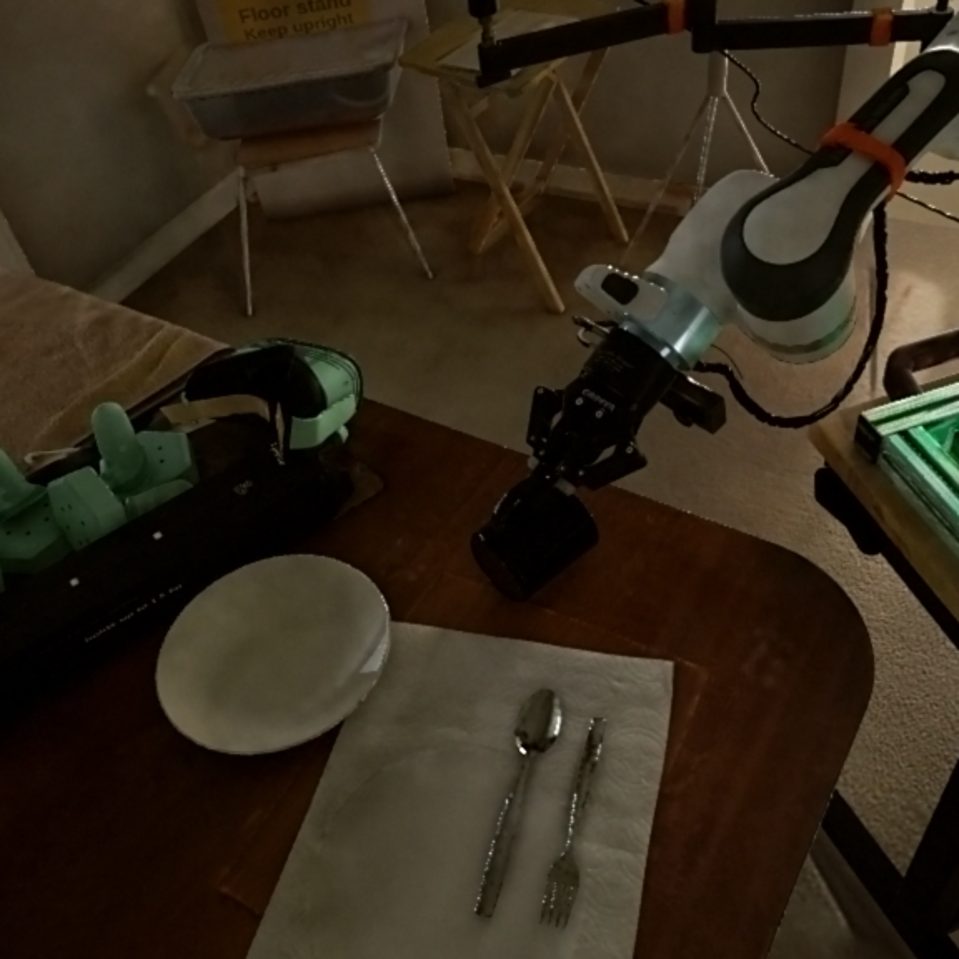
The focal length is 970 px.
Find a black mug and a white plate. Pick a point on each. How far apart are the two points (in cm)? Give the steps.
Black mug: at (535, 551), depth ≈ 87.5 cm
White plate: at (248, 645), depth ≈ 93.2 cm
Difference across the image ≈ 29.0 cm
Depth difference = 93.2 - 87.5 = 5.7 cm
Total distance = sqrt(difference across the image^2 + depth difference^2) = sqrt(29.0^2 + 5.7^2) = 29.6 cm
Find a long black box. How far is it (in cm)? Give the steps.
Location: (52, 616)
Opposite edges: (97, 539), (149, 627)
Size in the image = sqrt((149 - 97)^2 + (627 - 539)^2) = 102 px
True size ≈ 10.2 cm
Distance = focal length * true size / size in the image = 970 * 10.2 / 102 = 97.0 cm
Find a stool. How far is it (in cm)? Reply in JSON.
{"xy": [337, 144], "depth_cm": 253.6}
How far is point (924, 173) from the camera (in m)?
0.850
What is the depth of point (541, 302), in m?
2.609
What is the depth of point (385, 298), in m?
2.701
